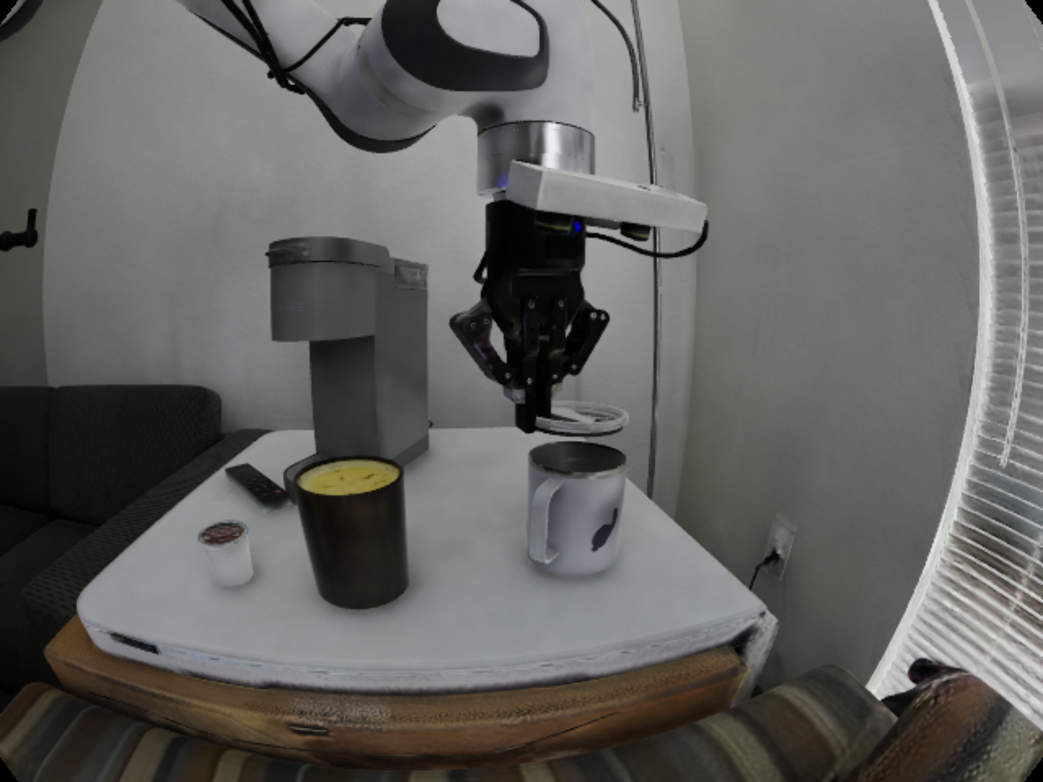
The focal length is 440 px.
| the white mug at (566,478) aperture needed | 83 millimeters. |
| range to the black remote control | 448 millimeters. |
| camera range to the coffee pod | 301 millimeters. |
